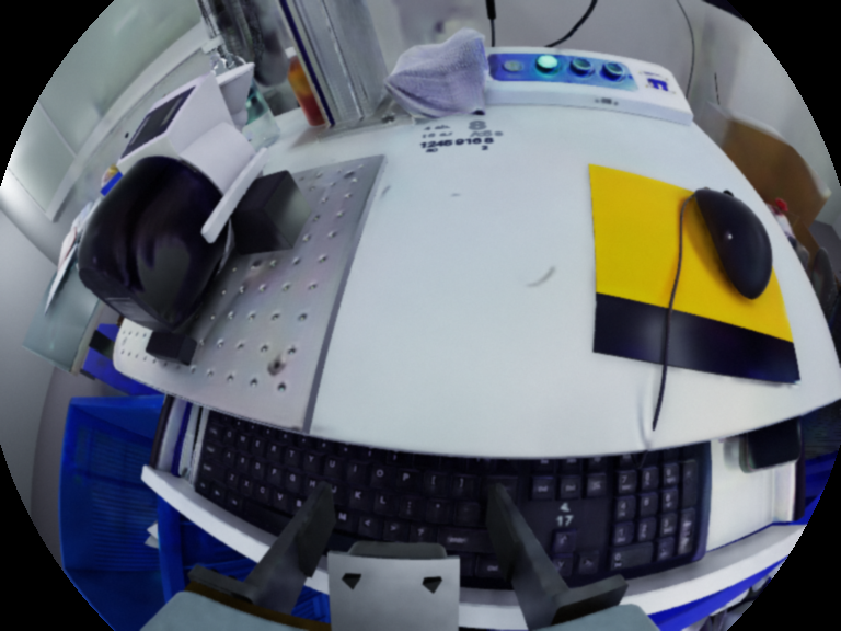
From the fingertips, the distance to point <221, 352> comes to 17.1 cm.
Relative to the end effector, point <254, 255> falls on the left.
To touch point <235, 427>, the robot must shift its gripper 16.3 cm to the left, 0.9 cm up and 8.1 cm forward.
Measured from the fingertips, the light purple cloth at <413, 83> is 39.6 cm away.
Ignoring sideways offset, point <254, 255> is ahead of the fingertips along the gripper's axis by 8.7 cm.
Per the wrist feed, pointing the jaws at point <254, 255> needs a move up.
